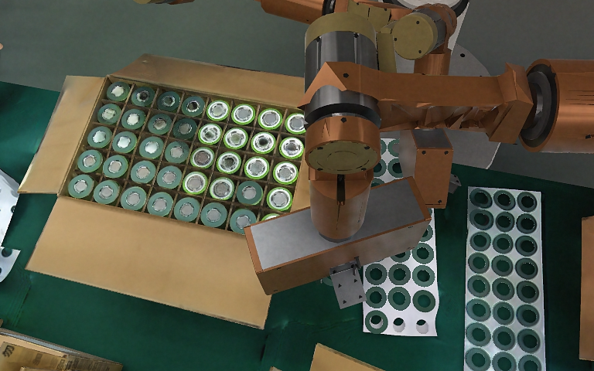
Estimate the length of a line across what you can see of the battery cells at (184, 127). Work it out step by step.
Actual span ~ 3.3 cm
Endpoints: (173, 125), (196, 131)
Span in the image = sqrt((196 - 173)**2 + (131 - 125)**2) = 24 px
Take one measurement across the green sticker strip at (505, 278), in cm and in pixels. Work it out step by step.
Actual span ~ 24.4 cm
Endpoints: (505, 188), (505, 356)
Span in the image = 356 - 188 = 168 px
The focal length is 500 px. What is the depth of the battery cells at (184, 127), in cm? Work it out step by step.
Distance = focal length * actual span / span in the image = 500 * 3.3 / 24 = 68.8 cm
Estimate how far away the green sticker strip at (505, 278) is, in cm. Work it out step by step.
Distance = focal length * actual span / span in the image = 500 * 24.4 / 168 = 72.6 cm
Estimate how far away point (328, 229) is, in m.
0.383
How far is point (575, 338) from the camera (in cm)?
68.0
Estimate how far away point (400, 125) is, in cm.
33.2
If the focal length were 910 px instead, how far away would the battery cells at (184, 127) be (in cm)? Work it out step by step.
Distance = focal length * actual span / span in the image = 910 * 3.3 / 24 = 125.1 cm
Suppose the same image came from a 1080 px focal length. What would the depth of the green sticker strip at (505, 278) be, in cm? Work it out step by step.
Distance = focal length * actual span / span in the image = 1080 * 24.4 / 168 = 156.9 cm
